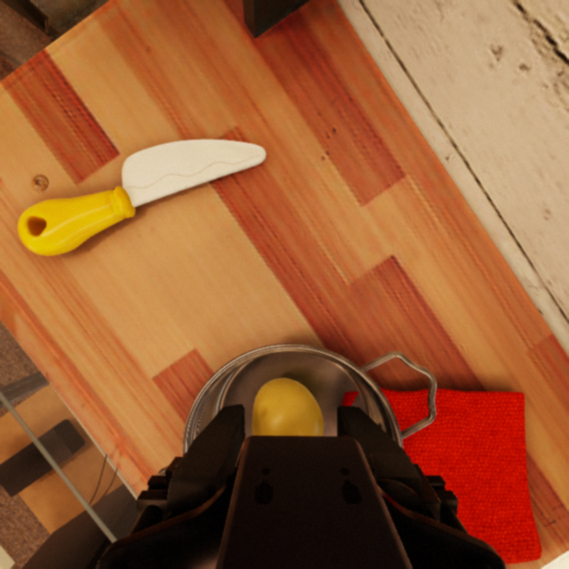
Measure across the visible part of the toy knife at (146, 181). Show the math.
Real size ~ 11.4 cm
Edge pixels: (20, 239), (234, 141)
Apparent size = sqrt((234 - 20)**2 + (239 - 141)**2) = 235 px
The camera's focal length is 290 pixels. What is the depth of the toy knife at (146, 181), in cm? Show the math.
Distance from the camera = focal length * real size / apparent size = 290 * 11.4 / 235 = 14.1 cm
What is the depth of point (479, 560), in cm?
7.0
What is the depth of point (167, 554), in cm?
7.0
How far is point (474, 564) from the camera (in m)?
0.070
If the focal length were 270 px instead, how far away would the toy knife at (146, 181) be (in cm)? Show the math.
Distance from the camera = focal length * real size / apparent size = 270 * 11.4 / 235 = 13.1 cm
